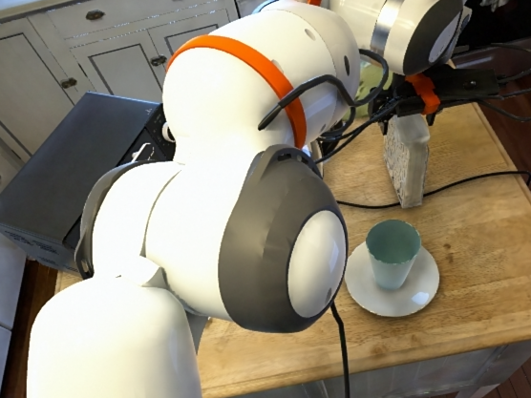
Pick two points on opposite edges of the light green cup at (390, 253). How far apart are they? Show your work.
Physical span ~ 8.4 cm
Opposite edges: (365, 241), (412, 264)
Apparent span = sqrt((412 - 365)**2 + (264 - 241)**2) = 52 px
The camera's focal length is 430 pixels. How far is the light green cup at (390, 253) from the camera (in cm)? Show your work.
Depth = focal length * physical span / apparent span = 430 * 8.4 / 52 = 69.5 cm
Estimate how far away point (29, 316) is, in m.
2.02
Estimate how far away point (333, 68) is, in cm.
32.6
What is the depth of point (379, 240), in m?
0.77
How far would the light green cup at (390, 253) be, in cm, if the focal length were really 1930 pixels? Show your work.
Depth = focal length * physical span / apparent span = 1930 * 8.4 / 52 = 311.8 cm
